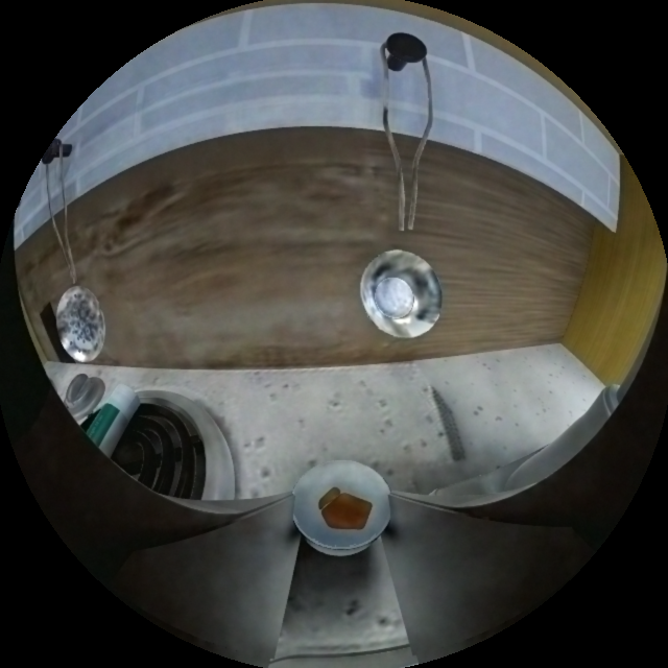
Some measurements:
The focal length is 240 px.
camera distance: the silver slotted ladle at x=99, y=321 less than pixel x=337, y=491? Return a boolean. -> false
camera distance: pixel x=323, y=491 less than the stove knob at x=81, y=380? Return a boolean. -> true
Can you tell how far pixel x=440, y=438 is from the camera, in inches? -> 4
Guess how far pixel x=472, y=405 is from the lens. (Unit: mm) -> 131
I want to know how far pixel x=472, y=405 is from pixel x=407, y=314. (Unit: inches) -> 3
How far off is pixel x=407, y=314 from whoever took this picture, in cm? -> 11
